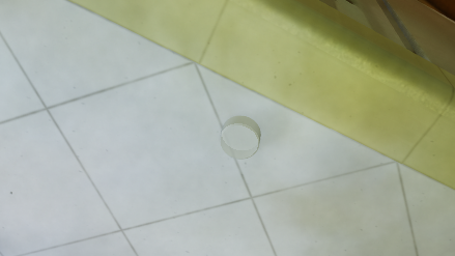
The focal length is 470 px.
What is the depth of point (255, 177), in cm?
34.4
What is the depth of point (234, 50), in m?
0.295
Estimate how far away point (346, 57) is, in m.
0.294
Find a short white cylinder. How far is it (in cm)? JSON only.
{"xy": [243, 144], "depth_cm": 31.5}
